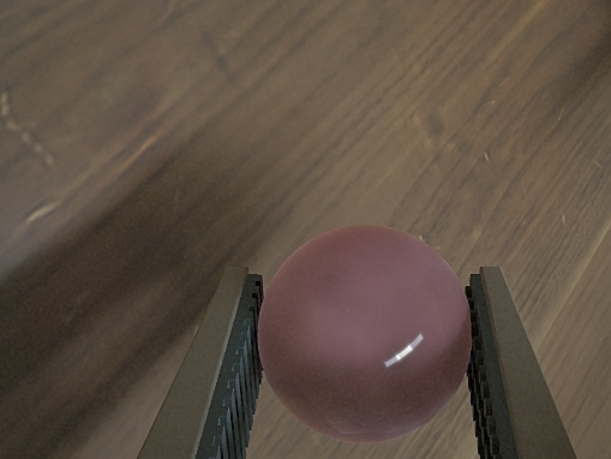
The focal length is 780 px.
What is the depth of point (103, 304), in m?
0.194
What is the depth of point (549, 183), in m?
0.338
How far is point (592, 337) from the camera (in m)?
0.353
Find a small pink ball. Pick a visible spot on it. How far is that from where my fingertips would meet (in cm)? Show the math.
Where the fingertips would meet: at (364, 309), depth ≈ 16.2 cm
Small pink ball: at (373, 305), depth ≈ 13.4 cm
Forward = object depth - fingertip depth = 13.4 - 16.2 = -2.8 cm
Right of the fingertips ≈ 0.2 cm
Down from the fingertips ≈ -0.6 cm
Straight-line distance = sqrt(forward^2 + right^2 + down^2) = sqrt((-2.8)^2 + 0.2^2 + (-0.6)^2) = 2.9 cm
